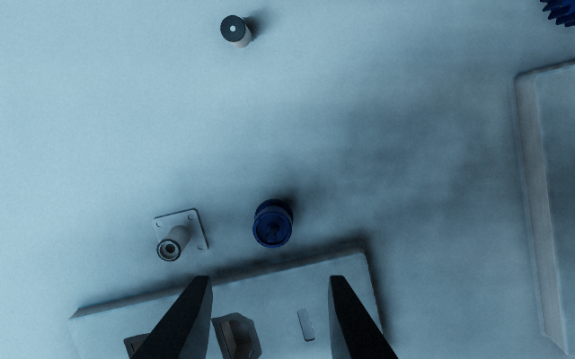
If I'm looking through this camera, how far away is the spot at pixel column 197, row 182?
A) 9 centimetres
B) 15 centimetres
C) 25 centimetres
B)
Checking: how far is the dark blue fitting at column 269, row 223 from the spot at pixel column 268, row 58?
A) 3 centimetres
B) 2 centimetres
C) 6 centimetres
C)
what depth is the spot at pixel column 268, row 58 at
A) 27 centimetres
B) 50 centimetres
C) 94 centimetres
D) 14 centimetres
D)
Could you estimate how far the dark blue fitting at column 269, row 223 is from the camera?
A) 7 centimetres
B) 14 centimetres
B)
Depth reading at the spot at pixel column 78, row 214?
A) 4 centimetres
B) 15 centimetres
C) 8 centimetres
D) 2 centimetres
B)
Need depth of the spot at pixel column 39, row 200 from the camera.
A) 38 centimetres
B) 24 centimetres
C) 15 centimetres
C)
